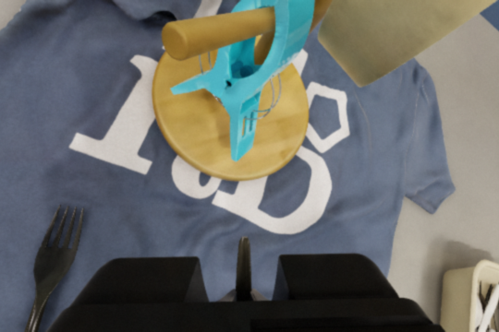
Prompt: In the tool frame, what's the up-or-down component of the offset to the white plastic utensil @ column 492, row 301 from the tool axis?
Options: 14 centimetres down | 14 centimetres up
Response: 14 centimetres down

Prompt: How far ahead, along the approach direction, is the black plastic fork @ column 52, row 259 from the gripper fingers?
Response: 3 centimetres

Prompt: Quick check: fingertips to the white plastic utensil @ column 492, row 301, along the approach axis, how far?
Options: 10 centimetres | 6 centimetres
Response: 10 centimetres

